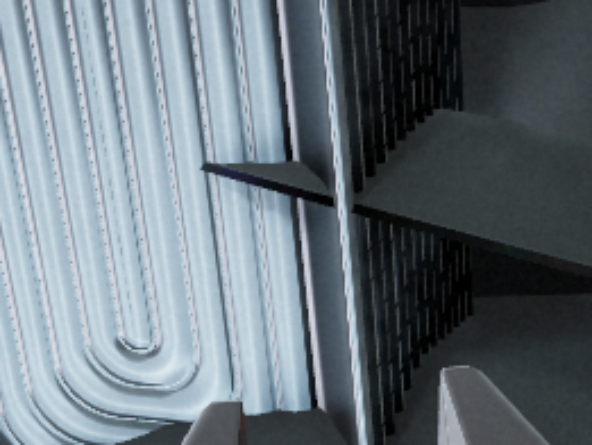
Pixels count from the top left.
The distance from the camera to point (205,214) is 23 cm.
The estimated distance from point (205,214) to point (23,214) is 4 cm.
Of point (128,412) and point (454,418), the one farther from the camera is point (128,412).
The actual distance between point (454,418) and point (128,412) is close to 16 cm.
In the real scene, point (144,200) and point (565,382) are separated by 8 cm, point to point.
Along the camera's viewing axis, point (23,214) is 24 cm out.
